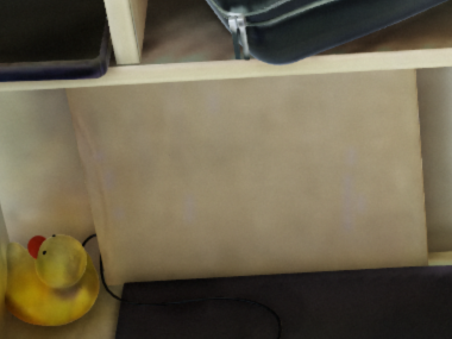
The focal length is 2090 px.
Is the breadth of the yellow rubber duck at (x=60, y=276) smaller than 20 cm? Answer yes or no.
Yes.
